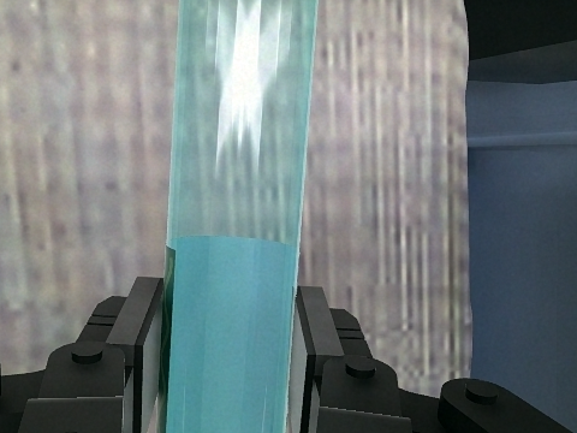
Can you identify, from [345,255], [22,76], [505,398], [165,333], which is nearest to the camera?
[505,398]

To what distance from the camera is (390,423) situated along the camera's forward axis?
0.287ft

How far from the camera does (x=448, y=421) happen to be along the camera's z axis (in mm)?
105

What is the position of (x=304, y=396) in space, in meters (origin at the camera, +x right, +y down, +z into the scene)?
(0.003, 0.032, 0.120)

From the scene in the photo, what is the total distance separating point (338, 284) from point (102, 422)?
14.3 centimetres

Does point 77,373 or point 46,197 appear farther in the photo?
point 46,197

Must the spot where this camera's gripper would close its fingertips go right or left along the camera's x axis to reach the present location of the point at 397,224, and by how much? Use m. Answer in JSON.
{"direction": "right", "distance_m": 0.049}

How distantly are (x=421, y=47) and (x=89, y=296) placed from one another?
12.8cm

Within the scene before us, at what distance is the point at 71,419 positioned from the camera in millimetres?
82

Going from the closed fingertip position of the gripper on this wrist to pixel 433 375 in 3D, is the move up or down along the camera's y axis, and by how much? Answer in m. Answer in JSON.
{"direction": "down", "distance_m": 0.028}

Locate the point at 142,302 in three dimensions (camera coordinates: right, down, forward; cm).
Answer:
(-2.9, 1.7, 13.4)

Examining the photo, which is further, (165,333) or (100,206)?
(100,206)

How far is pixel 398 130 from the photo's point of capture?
218mm

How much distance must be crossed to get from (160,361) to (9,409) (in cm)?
4.4

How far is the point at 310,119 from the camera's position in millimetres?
210

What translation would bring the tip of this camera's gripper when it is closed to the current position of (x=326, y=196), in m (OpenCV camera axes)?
(0.025, -0.032, 0.066)

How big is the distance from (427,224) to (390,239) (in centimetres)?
1.4

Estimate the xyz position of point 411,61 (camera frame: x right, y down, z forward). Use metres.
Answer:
(0.039, -0.049, 0.216)

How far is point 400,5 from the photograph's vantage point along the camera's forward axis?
0.213 metres

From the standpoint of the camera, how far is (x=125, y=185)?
0.652 feet

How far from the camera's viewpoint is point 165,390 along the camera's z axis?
139mm

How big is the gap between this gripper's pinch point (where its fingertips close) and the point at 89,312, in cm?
6.9

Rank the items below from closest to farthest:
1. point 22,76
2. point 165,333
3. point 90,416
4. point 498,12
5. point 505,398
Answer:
1. point 90,416
2. point 505,398
3. point 165,333
4. point 22,76
5. point 498,12

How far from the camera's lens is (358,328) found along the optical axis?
0.140m

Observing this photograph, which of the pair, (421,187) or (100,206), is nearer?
(100,206)
